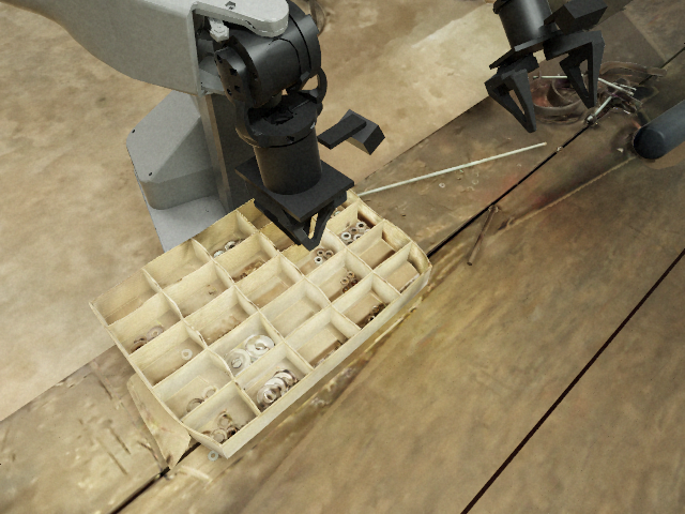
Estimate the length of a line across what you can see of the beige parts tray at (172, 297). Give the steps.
True span ≈ 34.4 cm
Opposite edges: (132, 397), (393, 224)
Span in the image = √((393 − 132)² + (397 − 224)²) = 313 px
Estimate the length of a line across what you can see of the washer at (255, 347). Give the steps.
True span ≈ 2.8 cm
Opposite edges: (248, 353), (268, 337)
Span in the image = √((268 − 248)² + (353 − 337)²) = 26 px
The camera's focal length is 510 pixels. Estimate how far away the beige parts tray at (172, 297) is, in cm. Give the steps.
Distance = focal length × true span / span in the image = 510 × 34.4 / 313 = 56.1 cm
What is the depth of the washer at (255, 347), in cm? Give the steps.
Distance = focal length × true span / span in the image = 510 × 2.8 / 26 = 54.9 cm
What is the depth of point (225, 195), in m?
1.301
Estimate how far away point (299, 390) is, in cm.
50.9
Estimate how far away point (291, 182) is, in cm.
45.7
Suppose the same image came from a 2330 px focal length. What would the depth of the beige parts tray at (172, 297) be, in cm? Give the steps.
Distance = focal length × true span / span in the image = 2330 × 34.4 / 313 = 256.1 cm
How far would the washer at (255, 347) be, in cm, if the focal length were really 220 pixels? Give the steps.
Distance = focal length × true span / span in the image = 220 × 2.8 / 26 = 23.7 cm
